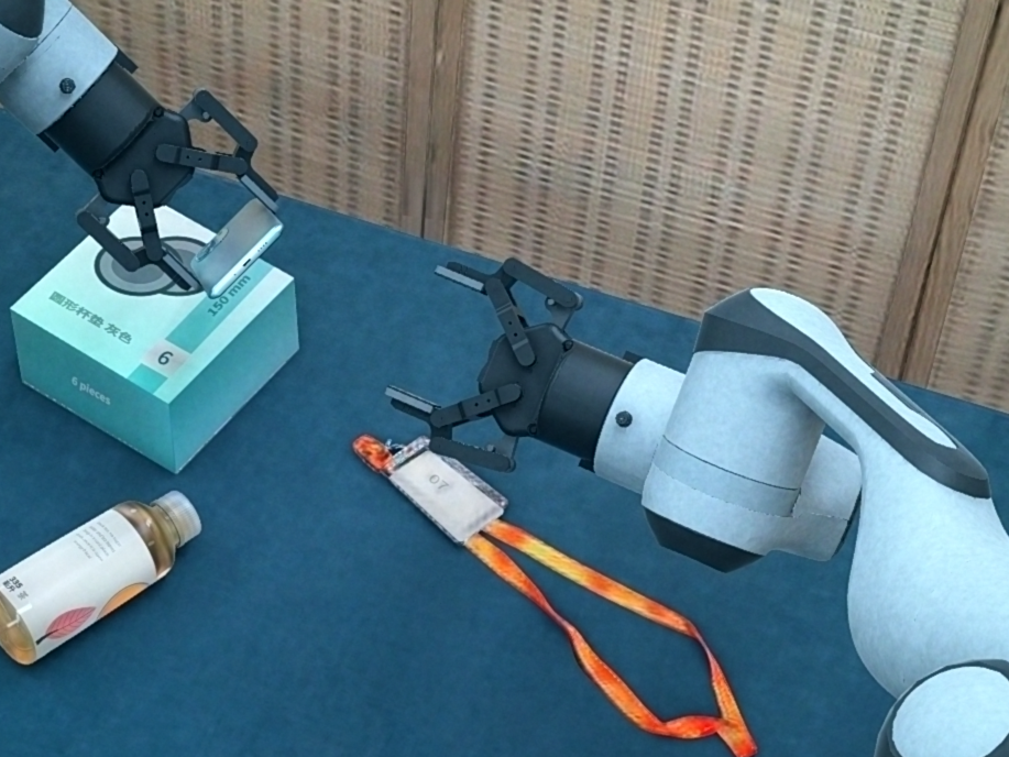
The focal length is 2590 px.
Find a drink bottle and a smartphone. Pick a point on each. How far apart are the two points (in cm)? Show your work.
Drink bottle: pixel (76, 600), depth ≈ 195.7 cm
Smartphone: pixel (219, 269), depth ≈ 187.9 cm
Offset in the image plane ≈ 27.2 cm
Depth offset = 195.7 − 187.9 = 7.8 cm
Distance = √(offset in the image plane² + depth offset²) = √(27.2² + 7.8²) = 28.3 cm
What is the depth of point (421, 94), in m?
2.575
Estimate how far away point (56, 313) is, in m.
2.068
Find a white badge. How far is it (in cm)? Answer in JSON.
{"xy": [436, 478], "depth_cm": 210.5}
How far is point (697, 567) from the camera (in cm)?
207.3
